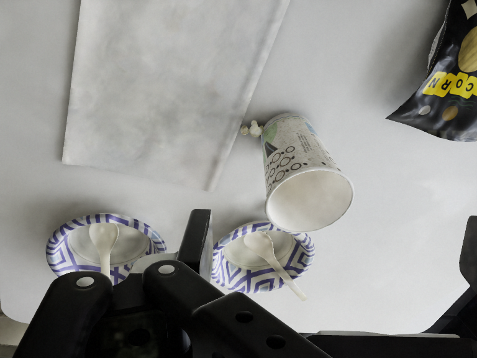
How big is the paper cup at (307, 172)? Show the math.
Actual span ≈ 12.6 cm
Endpoints: (305, 117), (311, 231)
Span in the image = √((311 − 305)² + (231 − 117)²) = 114 px
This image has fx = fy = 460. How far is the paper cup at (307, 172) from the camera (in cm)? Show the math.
Depth = focal length × actual span ÷ span in the image = 460 × 12.6 ÷ 114 = 50.8 cm
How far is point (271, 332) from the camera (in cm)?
8.4
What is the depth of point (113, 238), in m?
0.601
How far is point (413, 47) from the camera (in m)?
0.481
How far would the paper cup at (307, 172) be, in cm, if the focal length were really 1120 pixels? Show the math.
Depth = focal length × actual span ÷ span in the image = 1120 × 12.6 ÷ 114 = 123.8 cm
